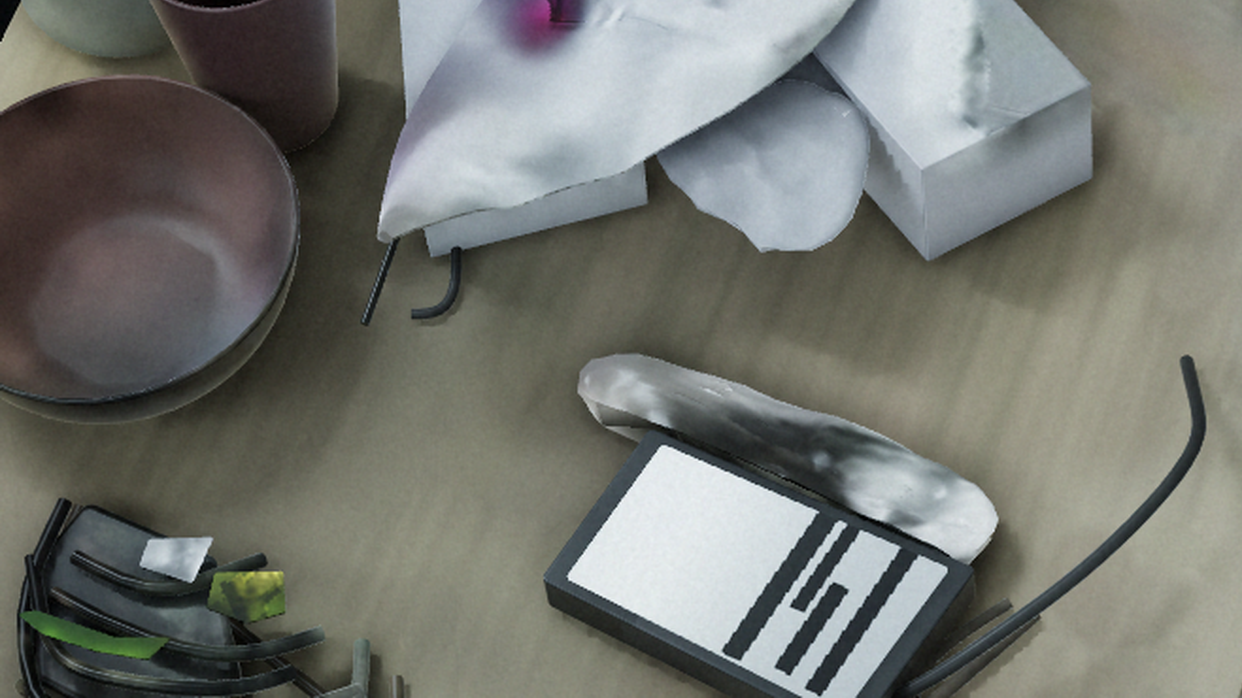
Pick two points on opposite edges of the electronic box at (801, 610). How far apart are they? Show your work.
Actual size ≈ 15.8 cm
Opposite edges: (585, 517), (924, 663)
Apparent size = √((924 − 585)² + (663 − 517)²) = 369 px
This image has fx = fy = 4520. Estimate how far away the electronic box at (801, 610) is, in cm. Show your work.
Depth = focal length × actual size ÷ apparent size = 4520 × 15.8 ÷ 369 = 193.5 cm
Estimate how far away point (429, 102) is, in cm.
196.2
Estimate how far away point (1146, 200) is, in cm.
200.0
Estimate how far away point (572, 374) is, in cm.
197.3
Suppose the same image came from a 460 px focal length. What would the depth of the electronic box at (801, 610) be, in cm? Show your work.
Depth = focal length × actual size ÷ apparent size = 460 × 15.8 ÷ 369 = 19.7 cm
